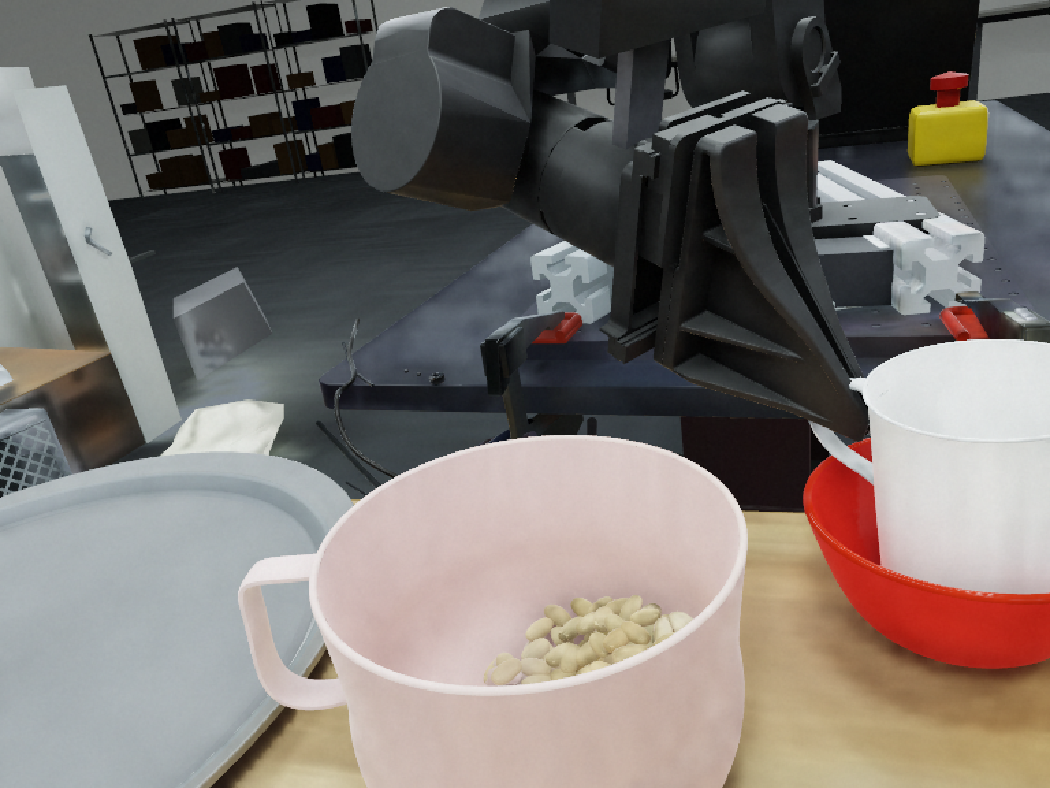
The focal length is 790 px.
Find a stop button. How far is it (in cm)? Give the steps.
Location: (944, 132)
Edge pixels: (948, 72), (948, 163)
Size in the image = 163 - 72 = 91 px
Real size ≈ 9.8 cm
Depth = focal length × real size / size in the image = 790 × 9.8 / 91 = 85.1 cm
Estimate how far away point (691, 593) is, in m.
0.277
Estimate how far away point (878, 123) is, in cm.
108.4
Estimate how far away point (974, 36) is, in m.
0.990
